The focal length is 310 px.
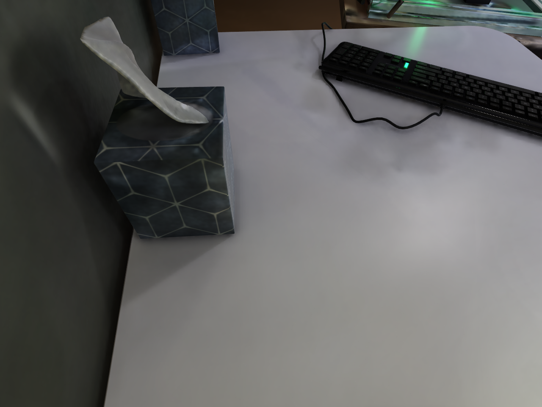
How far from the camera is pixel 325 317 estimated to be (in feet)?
1.040

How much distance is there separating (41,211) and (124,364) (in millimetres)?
158

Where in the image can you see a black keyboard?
(501,109)

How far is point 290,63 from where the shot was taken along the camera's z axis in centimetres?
61.7

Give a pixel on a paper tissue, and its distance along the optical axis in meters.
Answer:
(120, 55), 0.244 meters

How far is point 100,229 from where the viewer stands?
314mm

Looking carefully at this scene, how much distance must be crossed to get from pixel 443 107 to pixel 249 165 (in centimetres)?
34.8

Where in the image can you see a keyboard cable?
(380, 118)

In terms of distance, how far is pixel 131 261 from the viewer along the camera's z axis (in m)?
0.347

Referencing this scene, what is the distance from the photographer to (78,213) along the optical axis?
0.891 ft

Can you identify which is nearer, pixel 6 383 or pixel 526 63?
pixel 6 383

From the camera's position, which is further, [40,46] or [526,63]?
[526,63]

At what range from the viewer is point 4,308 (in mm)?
179

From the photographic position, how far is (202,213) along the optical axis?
1.101ft

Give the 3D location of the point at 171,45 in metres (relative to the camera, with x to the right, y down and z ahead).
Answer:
(-0.194, -0.306, 0.605)

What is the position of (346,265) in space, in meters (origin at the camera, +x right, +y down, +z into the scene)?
(0.086, 0.070, 0.354)

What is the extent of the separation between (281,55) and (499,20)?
1.891 feet

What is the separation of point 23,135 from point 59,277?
0.105 metres

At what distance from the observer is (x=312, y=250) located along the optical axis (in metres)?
0.364

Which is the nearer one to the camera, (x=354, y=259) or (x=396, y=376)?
(x=396, y=376)
